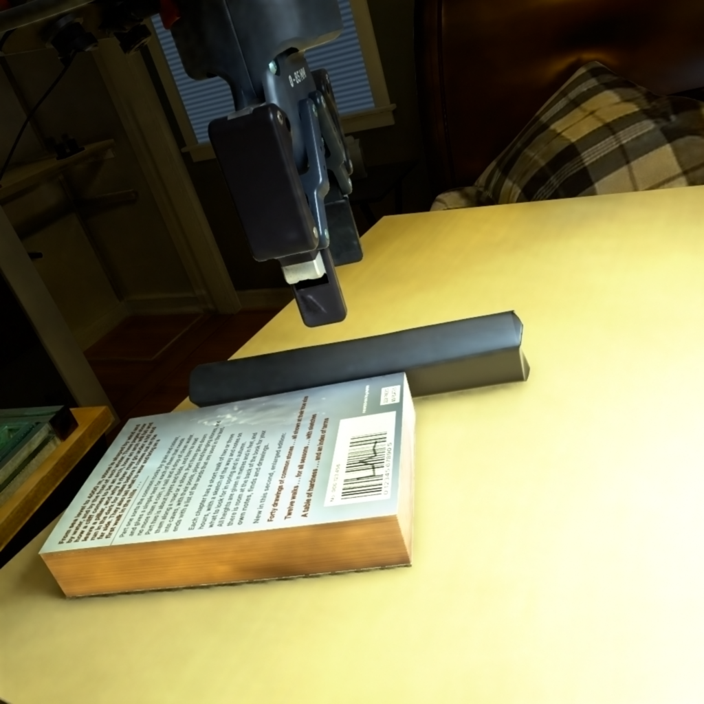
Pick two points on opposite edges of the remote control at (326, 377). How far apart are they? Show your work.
Actual span ≈ 18.8 cm
Edges: (189, 400), (521, 345)
Apparent span = √((521 - 189)² + (400 - 345)²) = 337 px
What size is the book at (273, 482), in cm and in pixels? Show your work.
Actual span ≈ 17.4 cm
Edges: (68, 506), (414, 467)
Apparent span = √((414 - 68)² + (506 - 467)²) = 348 px
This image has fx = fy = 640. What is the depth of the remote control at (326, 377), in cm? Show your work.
Distance = focal length × actual span / apparent span = 640 × 18.8 / 337 = 35.7 cm
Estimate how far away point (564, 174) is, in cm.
154.4
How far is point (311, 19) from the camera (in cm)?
26.4
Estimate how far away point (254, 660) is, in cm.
25.3
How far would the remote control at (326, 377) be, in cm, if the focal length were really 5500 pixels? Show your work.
Distance = focal length × actual span / apparent span = 5500 × 18.8 / 337 = 306.8 cm
